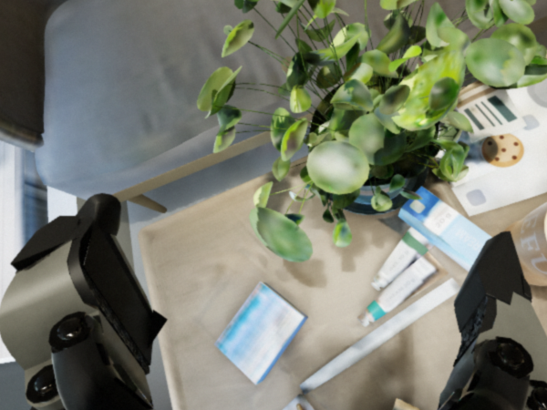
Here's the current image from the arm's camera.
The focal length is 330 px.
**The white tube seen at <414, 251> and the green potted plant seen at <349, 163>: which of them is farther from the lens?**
The white tube sits farther back.

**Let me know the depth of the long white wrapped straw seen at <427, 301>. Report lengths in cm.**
It's about 41.1 cm away.

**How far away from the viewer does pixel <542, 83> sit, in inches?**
Estimated at 17.8 in.

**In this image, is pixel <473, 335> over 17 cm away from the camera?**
no

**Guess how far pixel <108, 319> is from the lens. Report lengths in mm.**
Estimated at 88 mm.

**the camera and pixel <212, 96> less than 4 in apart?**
no

